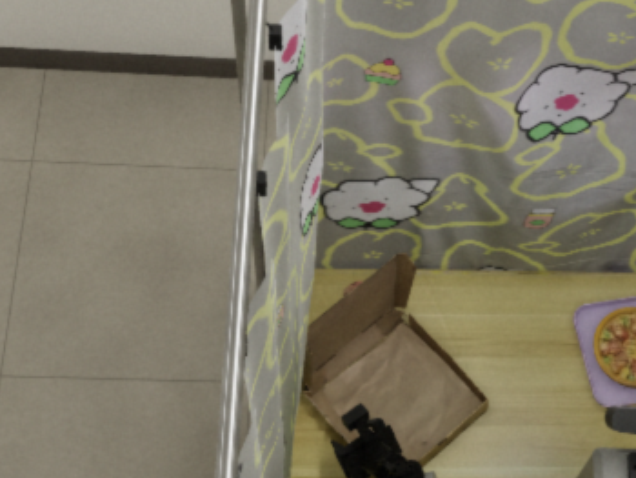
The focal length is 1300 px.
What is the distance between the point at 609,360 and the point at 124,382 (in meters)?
1.299

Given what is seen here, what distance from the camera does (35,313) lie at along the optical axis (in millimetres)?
3323

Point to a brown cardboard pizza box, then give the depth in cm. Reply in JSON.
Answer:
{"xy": [338, 326], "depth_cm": 233.7}

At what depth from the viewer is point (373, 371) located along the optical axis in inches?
96.88

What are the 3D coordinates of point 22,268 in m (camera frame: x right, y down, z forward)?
(-0.738, 0.075, 3.379)

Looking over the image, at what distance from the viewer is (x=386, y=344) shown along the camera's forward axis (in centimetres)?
248.5

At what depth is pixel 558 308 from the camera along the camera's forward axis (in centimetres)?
252.8

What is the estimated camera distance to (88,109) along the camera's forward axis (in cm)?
358.9

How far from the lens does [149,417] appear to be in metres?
3.202

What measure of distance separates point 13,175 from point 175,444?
0.859 m

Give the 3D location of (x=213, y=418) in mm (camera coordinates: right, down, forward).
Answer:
(-252, 439, 3199)

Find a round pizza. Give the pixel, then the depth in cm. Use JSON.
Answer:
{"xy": [629, 351], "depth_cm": 246.9}

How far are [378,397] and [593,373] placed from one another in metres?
0.419

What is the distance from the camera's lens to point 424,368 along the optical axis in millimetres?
2465

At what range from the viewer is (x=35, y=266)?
3381 millimetres

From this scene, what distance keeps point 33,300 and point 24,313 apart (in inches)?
1.55
